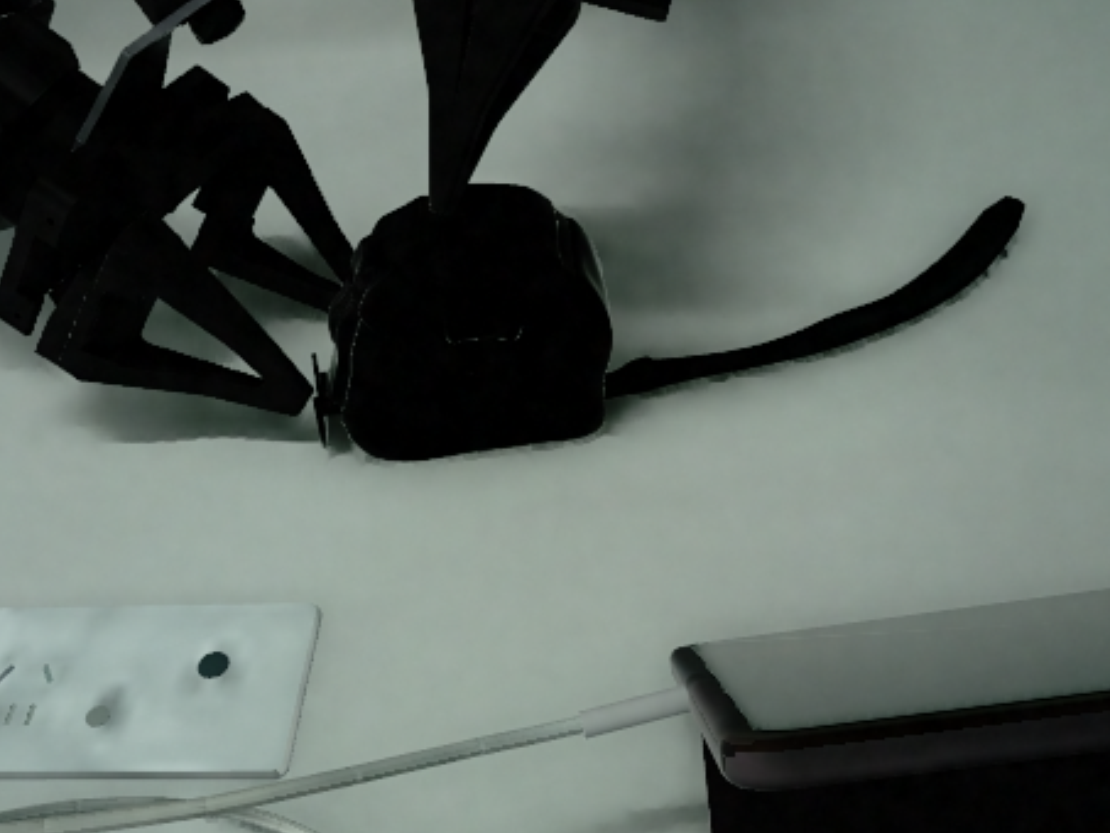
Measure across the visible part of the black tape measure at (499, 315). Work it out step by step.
True span ≈ 8.9 cm
Edges: (331, 339), (607, 300)
Span in pixels = sqrt((607 - 331)^2 + (339 - 300)^2) = 279 px
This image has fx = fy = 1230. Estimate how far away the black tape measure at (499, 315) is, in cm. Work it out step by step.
Depth = focal length * true span / span in pixels = 1230 * 8.9 / 279 = 39.2 cm
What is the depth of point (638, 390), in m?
0.427
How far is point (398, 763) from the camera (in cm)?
26.4
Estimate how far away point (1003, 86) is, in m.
0.534
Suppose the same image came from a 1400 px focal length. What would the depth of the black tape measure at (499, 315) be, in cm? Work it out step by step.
Depth = focal length * true span / span in pixels = 1400 * 8.9 / 279 = 44.7 cm
